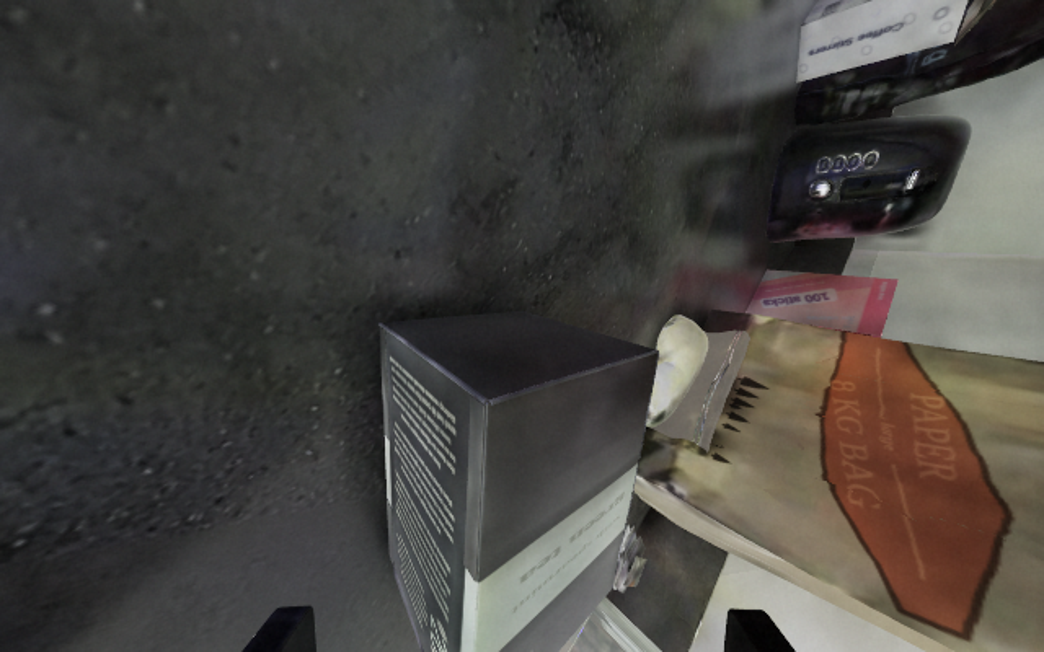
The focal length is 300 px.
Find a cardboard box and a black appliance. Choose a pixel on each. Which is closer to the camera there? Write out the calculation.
Cardboard box: at (498, 473), depth ≈ 7.8 cm
Black appliance: at (867, 186), depth ≈ 41.3 cm
Comparison: 7.8 < 41.3
Closer: cardboard box
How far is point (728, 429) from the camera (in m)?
0.317
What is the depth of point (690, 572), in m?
0.384
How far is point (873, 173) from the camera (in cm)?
40.4
